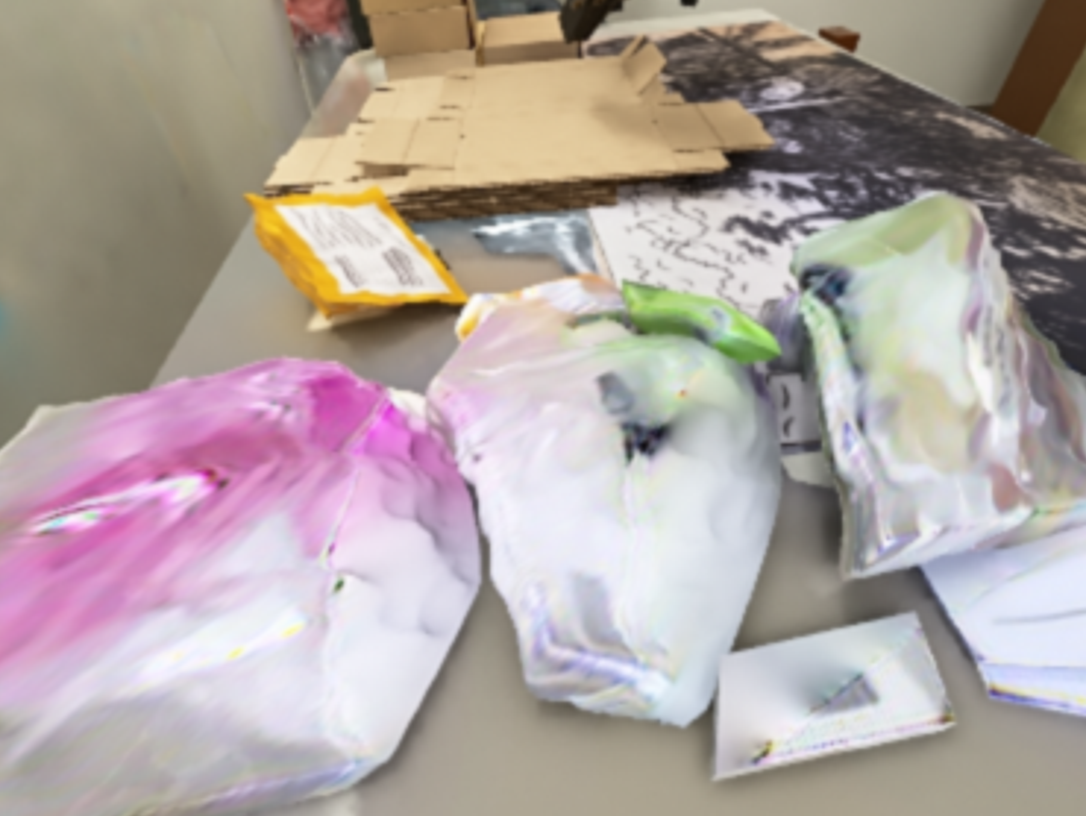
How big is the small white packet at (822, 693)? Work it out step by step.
Actual span ~ 7.7 cm
Endpoints: (713, 718), (936, 669)
Apparent span = sqrt((936 - 713)**2 + (718 - 669)**2) = 228 px
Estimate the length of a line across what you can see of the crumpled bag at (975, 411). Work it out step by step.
Actual span ~ 14.3 cm
Endpoints: (904, 203), (1021, 545)
Apparent span = sqrt((1021 - 904)**2 + (545 - 203)**2) = 361 px
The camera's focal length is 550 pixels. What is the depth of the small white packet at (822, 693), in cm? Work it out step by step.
Depth = focal length * actual span / apparent span = 550 * 7.7 / 228 = 18.6 cm
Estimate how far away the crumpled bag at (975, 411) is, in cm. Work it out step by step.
Depth = focal length * actual span / apparent span = 550 * 14.3 / 361 = 21.8 cm
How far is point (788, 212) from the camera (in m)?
0.42
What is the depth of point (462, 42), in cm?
68.7
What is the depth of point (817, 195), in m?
0.44
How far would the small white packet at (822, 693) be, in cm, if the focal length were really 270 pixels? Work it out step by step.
Depth = focal length * actual span / apparent span = 270 * 7.7 / 228 = 9.1 cm
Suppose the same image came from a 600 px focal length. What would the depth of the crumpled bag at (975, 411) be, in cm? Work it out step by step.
Depth = focal length * actual span / apparent span = 600 * 14.3 / 361 = 23.8 cm
